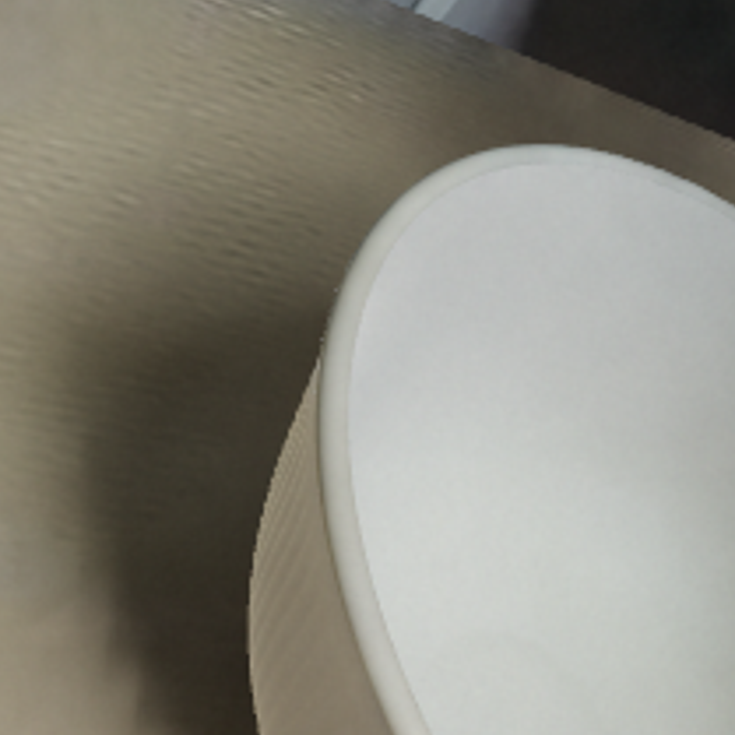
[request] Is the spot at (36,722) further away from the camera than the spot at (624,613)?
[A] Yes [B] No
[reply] B
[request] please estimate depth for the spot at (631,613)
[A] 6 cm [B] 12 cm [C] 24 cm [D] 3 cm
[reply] C
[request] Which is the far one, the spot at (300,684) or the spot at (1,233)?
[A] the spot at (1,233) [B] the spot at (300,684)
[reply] A
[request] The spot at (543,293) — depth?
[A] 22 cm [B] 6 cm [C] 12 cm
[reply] A
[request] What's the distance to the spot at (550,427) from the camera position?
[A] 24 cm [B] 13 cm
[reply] A
